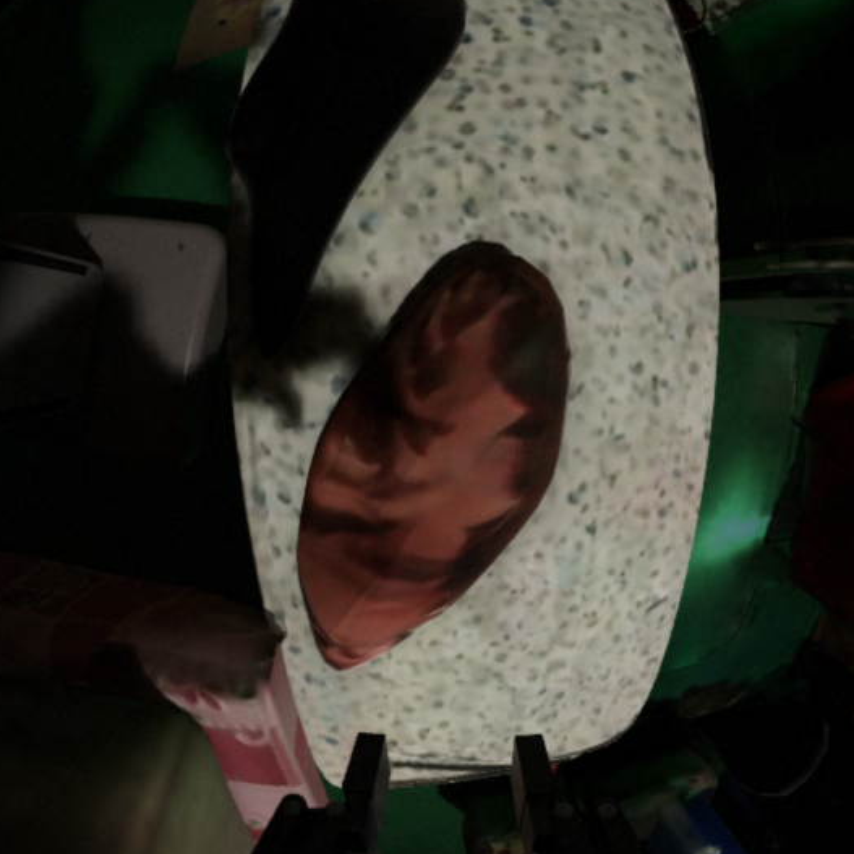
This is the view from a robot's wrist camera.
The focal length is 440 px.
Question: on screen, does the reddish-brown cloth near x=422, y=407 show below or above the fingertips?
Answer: above

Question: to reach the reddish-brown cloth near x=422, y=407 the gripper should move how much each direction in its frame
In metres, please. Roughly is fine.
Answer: left: 0.01, up: 0.09, forward: 0.12

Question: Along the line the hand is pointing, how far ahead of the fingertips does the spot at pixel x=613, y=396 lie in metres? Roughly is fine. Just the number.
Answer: 0.17

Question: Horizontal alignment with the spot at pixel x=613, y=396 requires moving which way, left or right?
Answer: right

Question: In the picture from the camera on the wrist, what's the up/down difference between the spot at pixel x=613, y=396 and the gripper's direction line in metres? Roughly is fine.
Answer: up: 0.09

